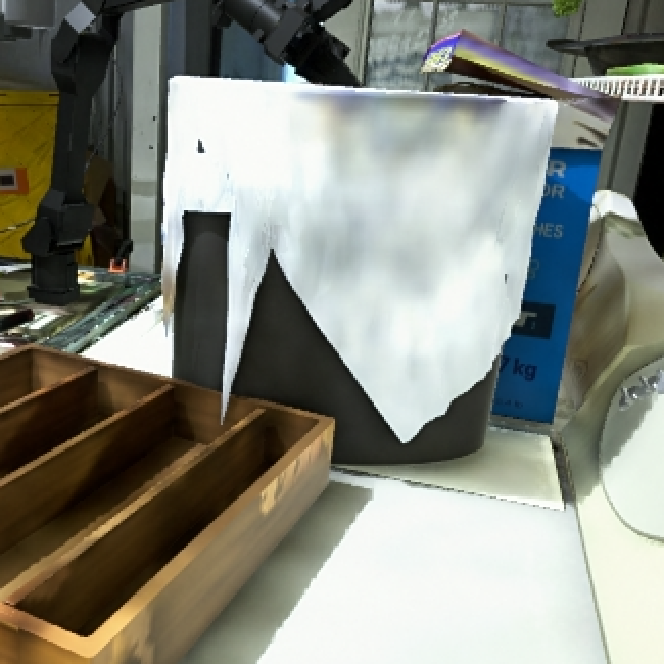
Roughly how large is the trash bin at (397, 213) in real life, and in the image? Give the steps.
True size ≈ 26.9 cm
Opposite edges: (339, 465), (363, 88)
Apparent size = sqrt((363 - 339)^2 + (465 - 88)^2) = 378 px
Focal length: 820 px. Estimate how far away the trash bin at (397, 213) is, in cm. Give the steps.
Depth = focal length * true size / apparent size = 820 * 26.9 / 378 = 58.4 cm
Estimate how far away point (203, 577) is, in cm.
40.6
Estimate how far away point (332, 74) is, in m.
0.965
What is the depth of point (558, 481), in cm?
61.3
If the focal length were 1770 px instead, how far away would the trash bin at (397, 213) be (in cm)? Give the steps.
Depth = focal length * true size / apparent size = 1770 * 26.9 / 378 = 126.0 cm
